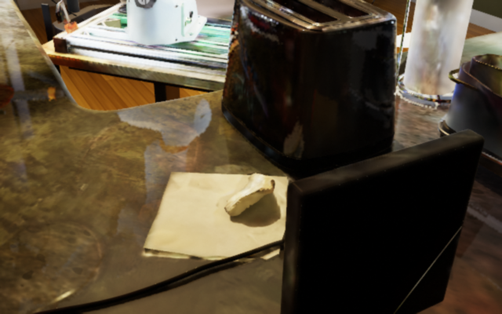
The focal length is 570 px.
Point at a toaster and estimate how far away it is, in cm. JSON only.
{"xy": [308, 85], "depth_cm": 68.4}
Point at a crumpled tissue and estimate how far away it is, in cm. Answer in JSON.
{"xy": [237, 206], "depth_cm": 64.3}
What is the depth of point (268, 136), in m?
0.75
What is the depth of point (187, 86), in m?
1.35
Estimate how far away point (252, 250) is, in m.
0.59
